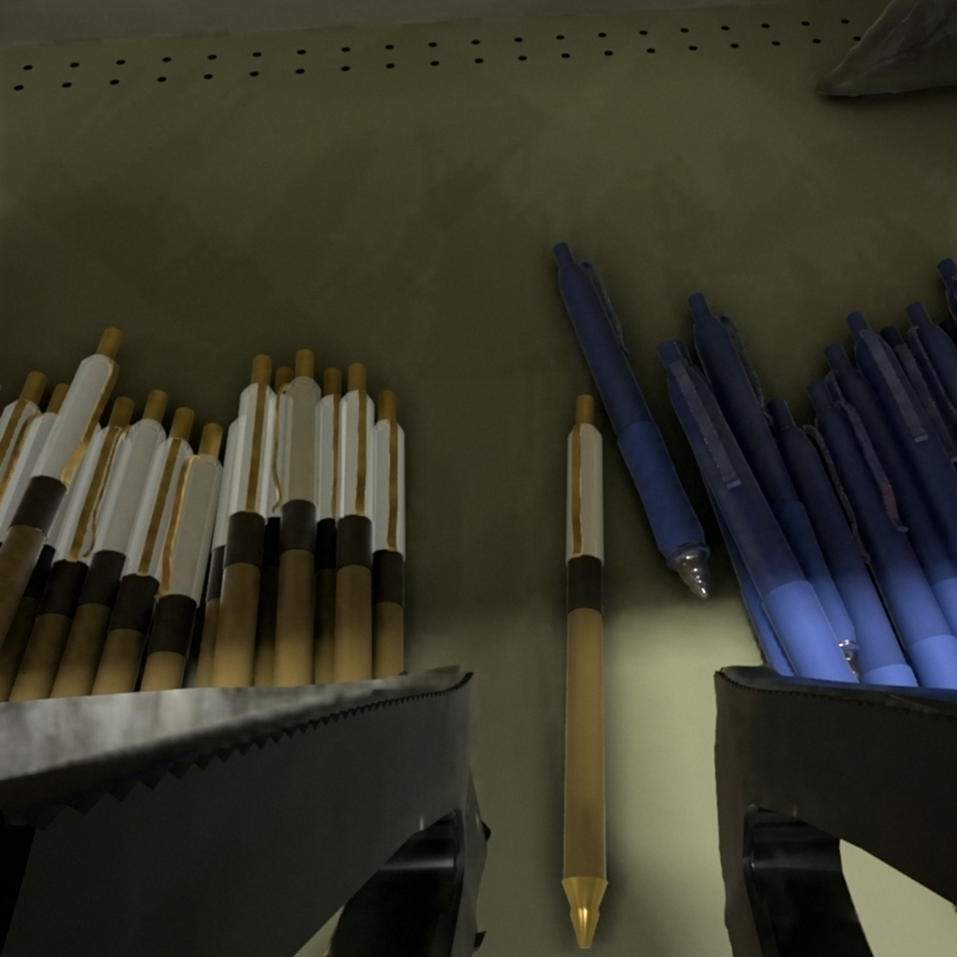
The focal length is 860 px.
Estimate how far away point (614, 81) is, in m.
0.382
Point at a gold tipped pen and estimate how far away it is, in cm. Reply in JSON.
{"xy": [586, 746], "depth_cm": 19.2}
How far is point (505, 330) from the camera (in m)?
0.285
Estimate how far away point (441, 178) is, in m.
0.336
